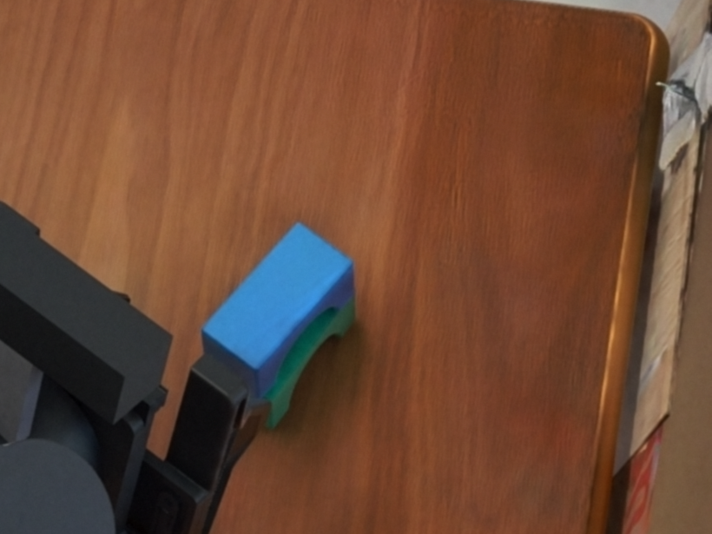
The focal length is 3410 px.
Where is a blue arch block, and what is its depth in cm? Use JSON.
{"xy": [245, 332], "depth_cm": 131.0}
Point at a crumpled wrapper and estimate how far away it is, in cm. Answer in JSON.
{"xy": [680, 104], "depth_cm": 139.6}
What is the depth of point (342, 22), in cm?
143.2
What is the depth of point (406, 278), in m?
1.38
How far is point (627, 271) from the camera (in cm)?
138.6
